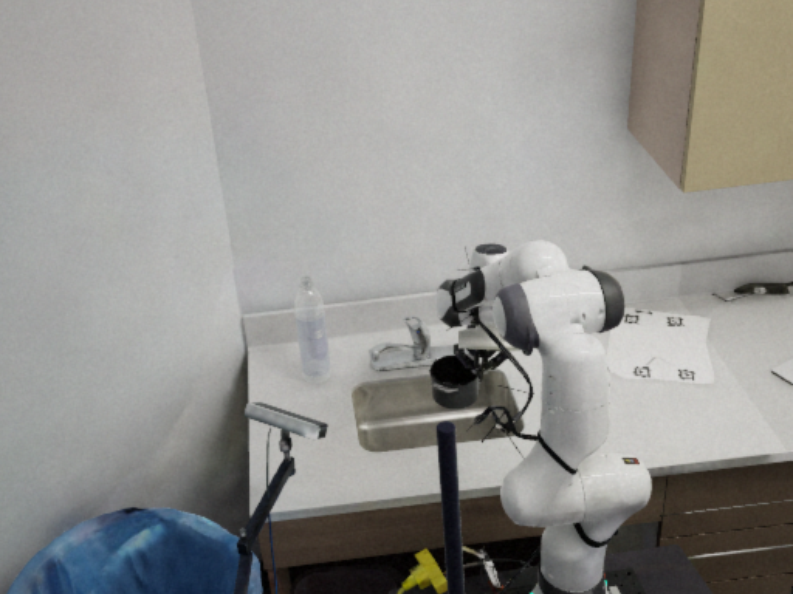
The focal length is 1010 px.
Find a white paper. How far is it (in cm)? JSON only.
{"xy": [660, 358], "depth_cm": 244.2}
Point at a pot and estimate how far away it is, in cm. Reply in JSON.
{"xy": [453, 392], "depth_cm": 226.7}
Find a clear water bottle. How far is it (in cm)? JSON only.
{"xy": [315, 362], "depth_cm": 246.7}
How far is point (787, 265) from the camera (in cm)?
262.0
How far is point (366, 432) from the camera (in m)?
2.555
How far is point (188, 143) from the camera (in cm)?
230.2
